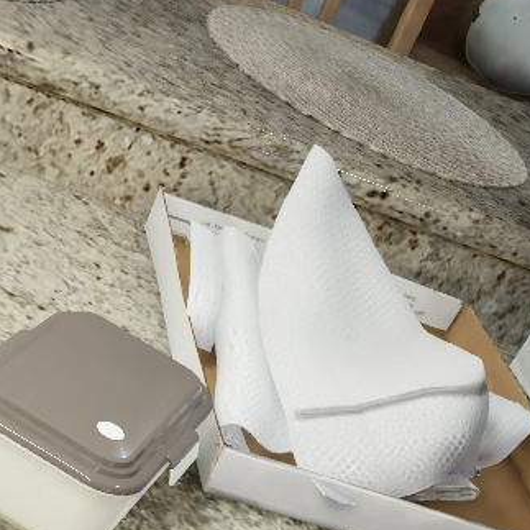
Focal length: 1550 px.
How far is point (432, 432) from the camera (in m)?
1.083
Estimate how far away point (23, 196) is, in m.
1.340
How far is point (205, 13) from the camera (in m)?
1.656
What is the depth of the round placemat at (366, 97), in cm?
163.7
